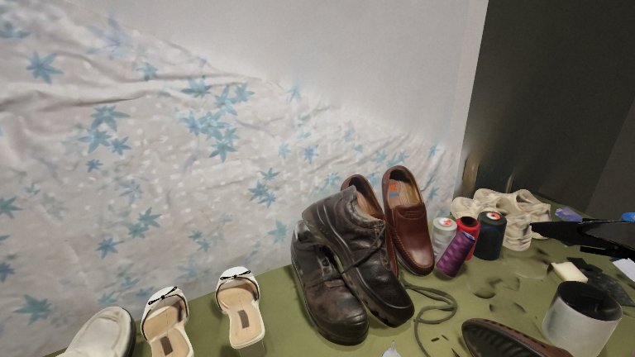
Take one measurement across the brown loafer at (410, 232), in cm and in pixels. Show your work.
True span ~ 29.5 cm
Edges: (392, 166), (423, 276)
Apparent span = sqrt((423 - 392)**2 + (276 - 166)**2) = 114 px
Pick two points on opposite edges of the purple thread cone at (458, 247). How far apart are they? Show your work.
True span ~ 10.3 cm
Edges: (444, 273), (467, 233)
Apparent span = sqrt((467 - 444)**2 + (273 - 233)**2) = 46 px
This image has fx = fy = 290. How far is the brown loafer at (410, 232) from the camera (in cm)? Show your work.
Distance = focal length * true span / apparent span = 290 * 29.5 / 114 = 75.0 cm
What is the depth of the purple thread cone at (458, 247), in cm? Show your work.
Distance = focal length * true span / apparent span = 290 * 10.3 / 46 = 64.9 cm
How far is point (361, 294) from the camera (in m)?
0.553
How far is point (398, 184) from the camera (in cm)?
82.0
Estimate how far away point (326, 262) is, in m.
0.608
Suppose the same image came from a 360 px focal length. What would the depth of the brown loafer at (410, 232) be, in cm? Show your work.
Distance = focal length * true span / apparent span = 360 * 29.5 / 114 = 93.2 cm
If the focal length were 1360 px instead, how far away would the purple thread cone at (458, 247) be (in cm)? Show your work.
Distance = focal length * true span / apparent span = 1360 * 10.3 / 46 = 304.5 cm
